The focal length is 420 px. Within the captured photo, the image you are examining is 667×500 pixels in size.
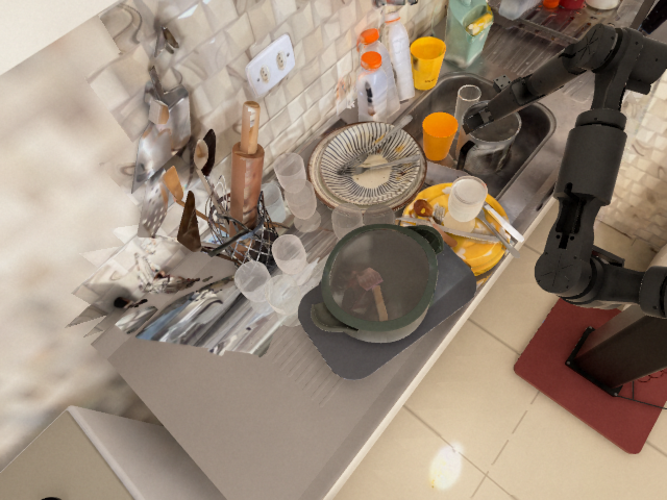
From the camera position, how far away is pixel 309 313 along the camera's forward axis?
804mm

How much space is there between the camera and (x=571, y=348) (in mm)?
1625

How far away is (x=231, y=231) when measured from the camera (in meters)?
0.854

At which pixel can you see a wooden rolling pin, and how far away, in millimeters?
(247, 153), 719 millimeters

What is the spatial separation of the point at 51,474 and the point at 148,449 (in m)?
0.229

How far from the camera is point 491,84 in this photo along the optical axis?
1151mm

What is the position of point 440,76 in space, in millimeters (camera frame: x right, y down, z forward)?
(301, -489, 1184)

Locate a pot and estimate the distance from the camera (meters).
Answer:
(399, 284), 0.709 meters

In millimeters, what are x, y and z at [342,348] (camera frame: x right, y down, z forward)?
(16, 179, 765)

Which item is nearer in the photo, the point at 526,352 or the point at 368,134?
the point at 368,134

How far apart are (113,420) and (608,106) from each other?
3.826 ft

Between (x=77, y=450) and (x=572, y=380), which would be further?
(x=572, y=380)

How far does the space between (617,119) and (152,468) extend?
1.105 m

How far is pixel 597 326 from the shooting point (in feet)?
5.427

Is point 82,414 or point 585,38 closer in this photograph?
point 585,38

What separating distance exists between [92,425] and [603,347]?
148.0 cm

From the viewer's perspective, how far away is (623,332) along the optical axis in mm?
1260

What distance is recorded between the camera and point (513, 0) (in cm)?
113.8

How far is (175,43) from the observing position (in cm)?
64.4

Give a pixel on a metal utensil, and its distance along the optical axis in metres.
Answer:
(166,141), 0.734 metres
